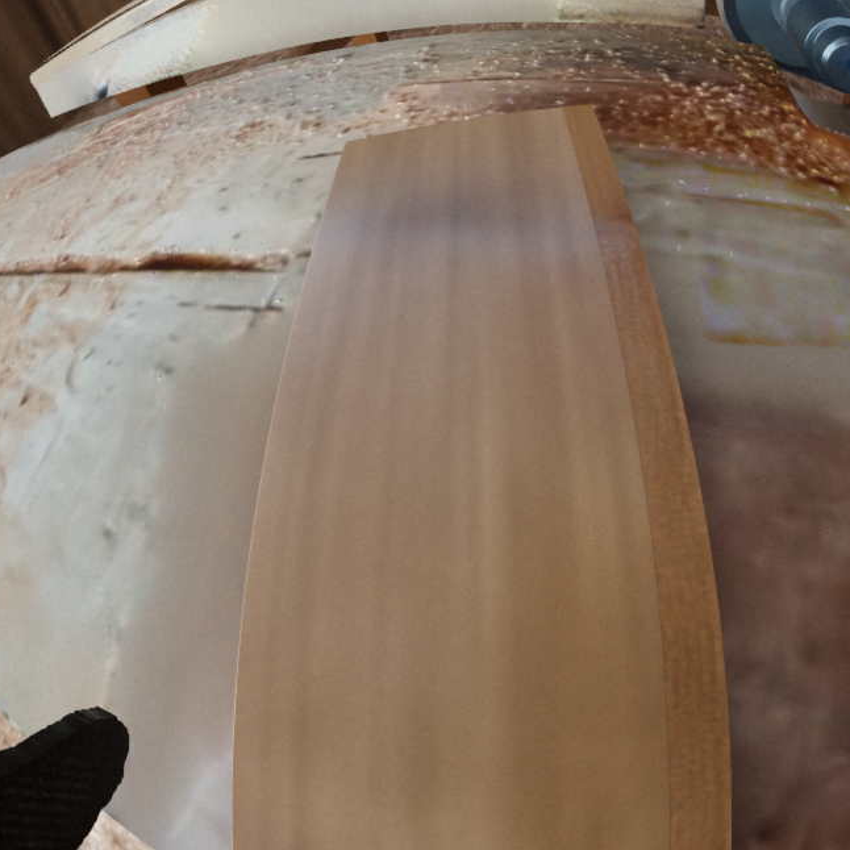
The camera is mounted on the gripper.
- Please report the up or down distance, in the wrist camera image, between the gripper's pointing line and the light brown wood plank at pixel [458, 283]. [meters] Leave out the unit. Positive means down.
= -0.074
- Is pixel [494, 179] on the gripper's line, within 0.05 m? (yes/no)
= No
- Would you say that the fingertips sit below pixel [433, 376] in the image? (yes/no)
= Yes
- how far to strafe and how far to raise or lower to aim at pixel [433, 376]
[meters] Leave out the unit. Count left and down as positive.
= (0.011, -0.053)
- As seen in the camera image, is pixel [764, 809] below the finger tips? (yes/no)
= Yes
